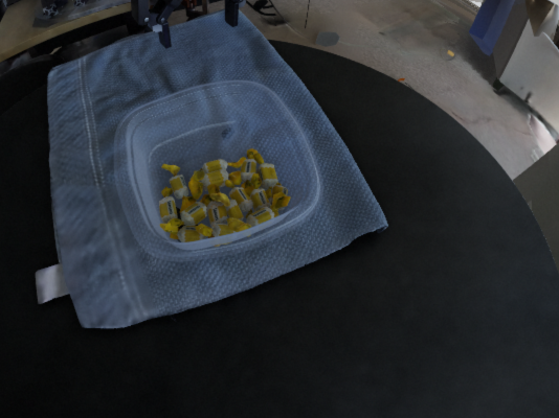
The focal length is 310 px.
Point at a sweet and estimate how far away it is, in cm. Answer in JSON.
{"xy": [222, 175], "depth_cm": 29.1}
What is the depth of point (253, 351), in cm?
25.8
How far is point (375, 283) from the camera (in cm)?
28.4
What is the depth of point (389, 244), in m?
0.301
